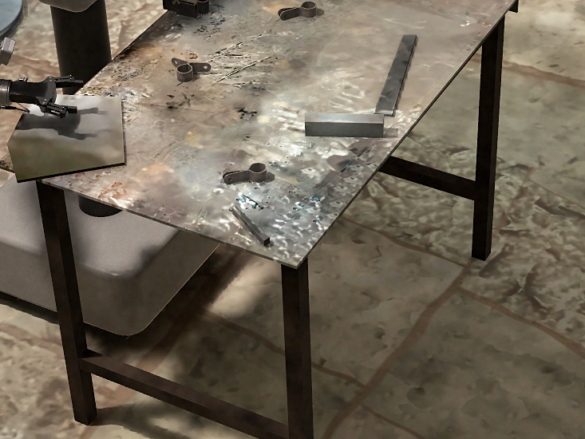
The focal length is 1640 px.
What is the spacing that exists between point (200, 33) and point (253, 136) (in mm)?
437

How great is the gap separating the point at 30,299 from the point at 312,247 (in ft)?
4.009

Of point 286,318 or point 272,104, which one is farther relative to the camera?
point 272,104

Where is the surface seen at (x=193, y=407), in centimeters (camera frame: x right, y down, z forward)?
(-22.6, 43.0, 376.0)

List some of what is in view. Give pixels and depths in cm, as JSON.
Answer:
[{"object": "dark flat steel bar", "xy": [382, 105], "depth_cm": 364.5}, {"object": "grey metal bar", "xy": [262, 236], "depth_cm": 329.1}, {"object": "grey steel block", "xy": [324, 122], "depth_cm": 354.9}, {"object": "grey steel ring clamp", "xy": [308, 10], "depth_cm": 393.6}, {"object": "upright pipe jig", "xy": [177, 5], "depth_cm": 396.3}]

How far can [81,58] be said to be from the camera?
3.916 metres

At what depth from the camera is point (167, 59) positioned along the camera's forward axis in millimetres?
3829

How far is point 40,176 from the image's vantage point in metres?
3.482

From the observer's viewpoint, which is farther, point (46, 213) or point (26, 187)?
point (26, 187)

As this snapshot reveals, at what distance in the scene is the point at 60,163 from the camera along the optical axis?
3.515 meters

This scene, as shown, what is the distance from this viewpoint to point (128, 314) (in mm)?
4120

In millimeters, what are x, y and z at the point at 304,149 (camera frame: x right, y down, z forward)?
(26, -150, 3540)

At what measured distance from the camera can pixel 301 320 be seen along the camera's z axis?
3.401 meters

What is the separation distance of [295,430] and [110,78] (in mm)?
909

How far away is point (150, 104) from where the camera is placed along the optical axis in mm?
3690

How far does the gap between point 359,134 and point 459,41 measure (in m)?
0.446

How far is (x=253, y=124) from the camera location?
361.9cm

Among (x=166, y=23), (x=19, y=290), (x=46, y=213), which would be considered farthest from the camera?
(x=19, y=290)
